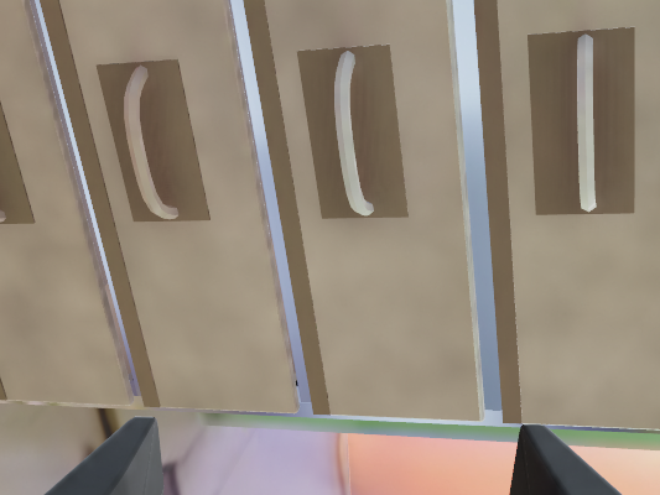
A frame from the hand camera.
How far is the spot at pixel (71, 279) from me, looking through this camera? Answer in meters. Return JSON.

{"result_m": 0.26}

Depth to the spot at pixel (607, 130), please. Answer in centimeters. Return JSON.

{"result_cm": 20}

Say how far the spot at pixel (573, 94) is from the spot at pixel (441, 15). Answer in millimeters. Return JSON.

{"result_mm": 34}

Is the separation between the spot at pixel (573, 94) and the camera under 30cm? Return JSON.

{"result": true}

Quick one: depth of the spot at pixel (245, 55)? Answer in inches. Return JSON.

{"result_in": 9}

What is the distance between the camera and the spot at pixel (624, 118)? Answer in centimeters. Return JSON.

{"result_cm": 20}

